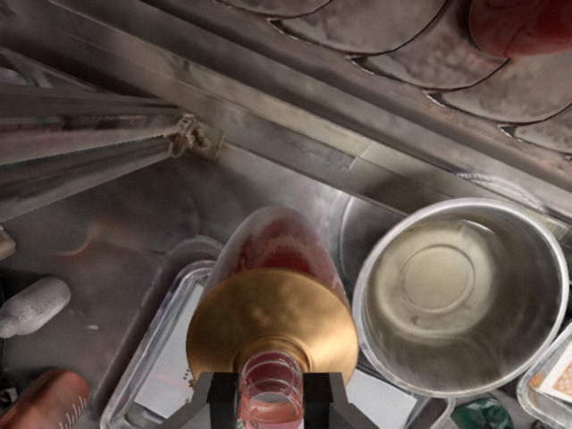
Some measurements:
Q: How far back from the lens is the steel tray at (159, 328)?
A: 38.1 centimeters
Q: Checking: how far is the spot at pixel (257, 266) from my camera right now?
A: 15.9 centimeters
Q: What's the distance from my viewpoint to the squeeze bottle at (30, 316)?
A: 32.9 centimeters
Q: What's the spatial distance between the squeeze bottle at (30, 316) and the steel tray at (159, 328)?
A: 11.5 centimeters
